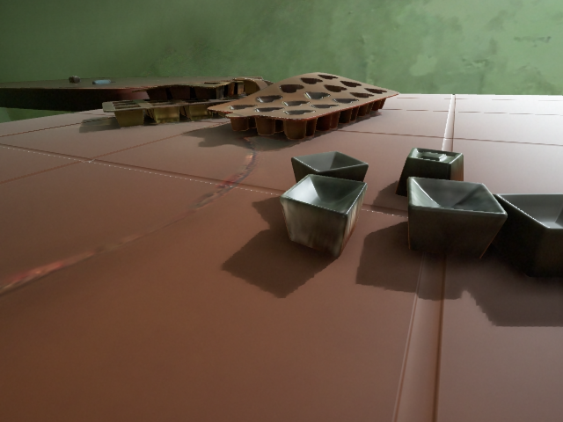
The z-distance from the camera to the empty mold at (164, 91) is 379 mm.
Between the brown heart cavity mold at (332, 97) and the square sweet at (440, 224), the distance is 256 mm.
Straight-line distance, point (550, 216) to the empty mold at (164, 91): 393 mm.
